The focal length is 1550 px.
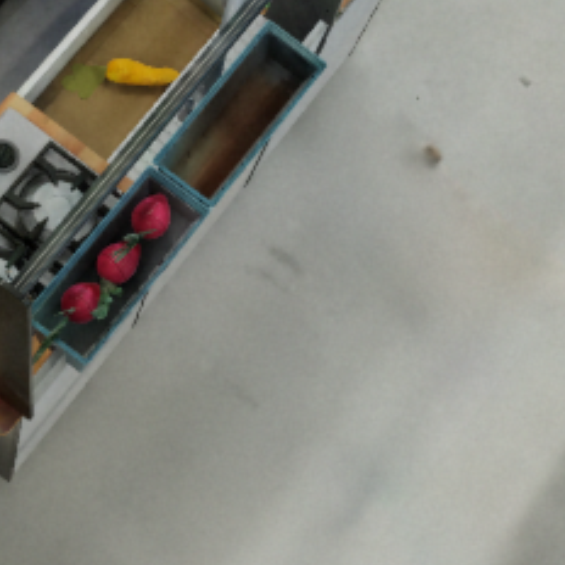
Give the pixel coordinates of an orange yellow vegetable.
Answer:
(86, 81)

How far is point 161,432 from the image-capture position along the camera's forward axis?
2663 mm

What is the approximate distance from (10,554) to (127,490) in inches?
8.74

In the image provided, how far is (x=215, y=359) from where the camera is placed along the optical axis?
107.04 inches

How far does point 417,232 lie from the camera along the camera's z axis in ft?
9.393

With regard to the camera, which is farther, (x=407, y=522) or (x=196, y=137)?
(x=407, y=522)

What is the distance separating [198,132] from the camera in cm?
208.2

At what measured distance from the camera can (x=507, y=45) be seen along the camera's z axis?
3010 mm

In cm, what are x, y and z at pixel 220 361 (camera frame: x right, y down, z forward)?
(-10.9, 13.9, 271.9)

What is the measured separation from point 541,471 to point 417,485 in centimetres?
23.6

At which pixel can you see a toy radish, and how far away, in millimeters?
(88, 295), 1941 millimeters

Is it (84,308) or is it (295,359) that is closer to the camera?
(84,308)

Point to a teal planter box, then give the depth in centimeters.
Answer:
(235, 103), 211.7 centimeters

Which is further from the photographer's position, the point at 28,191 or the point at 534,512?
the point at 534,512

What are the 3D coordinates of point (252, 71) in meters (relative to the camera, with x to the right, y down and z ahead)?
(-0.041, -0.286, 2.132)

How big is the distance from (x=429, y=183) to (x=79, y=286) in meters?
1.100

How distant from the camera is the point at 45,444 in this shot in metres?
2.617

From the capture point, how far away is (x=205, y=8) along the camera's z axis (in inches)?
92.82

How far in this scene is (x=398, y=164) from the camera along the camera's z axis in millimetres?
2894

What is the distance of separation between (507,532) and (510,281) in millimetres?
466
